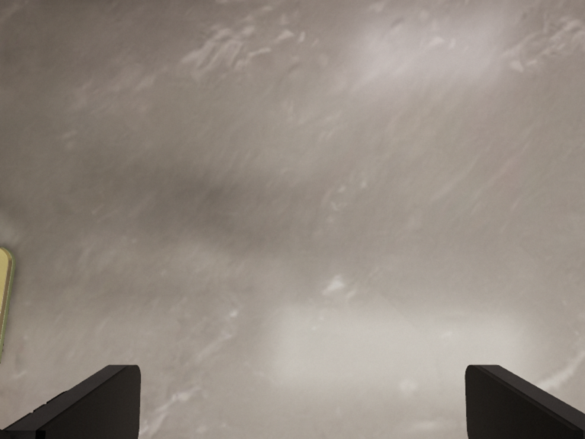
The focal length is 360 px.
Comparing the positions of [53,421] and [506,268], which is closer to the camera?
[53,421]

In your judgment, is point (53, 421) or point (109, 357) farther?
point (109, 357)

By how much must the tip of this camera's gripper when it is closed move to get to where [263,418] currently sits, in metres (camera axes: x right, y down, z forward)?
(-0.020, 0.068, 0.112)

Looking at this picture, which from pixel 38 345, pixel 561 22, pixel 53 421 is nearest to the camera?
pixel 53 421

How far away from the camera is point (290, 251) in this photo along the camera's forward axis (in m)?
0.220

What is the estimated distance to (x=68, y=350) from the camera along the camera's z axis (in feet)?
0.700

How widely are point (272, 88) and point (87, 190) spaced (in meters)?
0.129

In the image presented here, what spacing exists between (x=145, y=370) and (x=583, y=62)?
332 mm

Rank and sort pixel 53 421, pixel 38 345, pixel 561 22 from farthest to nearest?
pixel 561 22 > pixel 38 345 > pixel 53 421

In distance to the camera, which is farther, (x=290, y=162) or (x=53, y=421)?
(x=290, y=162)

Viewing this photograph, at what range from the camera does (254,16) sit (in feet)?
0.754

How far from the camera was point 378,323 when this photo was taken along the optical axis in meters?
0.218

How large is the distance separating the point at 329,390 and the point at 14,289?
19.6 centimetres

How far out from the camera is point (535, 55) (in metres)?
0.232

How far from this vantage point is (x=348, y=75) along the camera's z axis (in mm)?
229

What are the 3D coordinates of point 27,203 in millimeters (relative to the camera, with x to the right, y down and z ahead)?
(-160, -10, 219)

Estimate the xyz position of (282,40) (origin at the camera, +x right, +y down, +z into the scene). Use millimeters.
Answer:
(-6, -113, 229)

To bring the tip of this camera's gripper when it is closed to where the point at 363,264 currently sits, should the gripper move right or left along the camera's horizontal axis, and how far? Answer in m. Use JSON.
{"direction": "right", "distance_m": 0.040}

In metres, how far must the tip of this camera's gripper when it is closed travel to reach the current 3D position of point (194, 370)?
0.135

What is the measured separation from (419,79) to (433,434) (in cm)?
21.6

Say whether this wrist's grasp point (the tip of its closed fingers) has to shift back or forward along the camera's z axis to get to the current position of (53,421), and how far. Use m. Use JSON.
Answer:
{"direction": "back", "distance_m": 0.039}

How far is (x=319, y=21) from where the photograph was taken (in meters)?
0.231

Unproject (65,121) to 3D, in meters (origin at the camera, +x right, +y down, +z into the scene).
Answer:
(-0.139, -0.060, 0.222)

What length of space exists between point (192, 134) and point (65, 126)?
0.254ft

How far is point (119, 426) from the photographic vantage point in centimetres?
8.4

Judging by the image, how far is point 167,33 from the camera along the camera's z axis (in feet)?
0.747

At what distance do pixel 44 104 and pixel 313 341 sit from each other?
21.8 cm
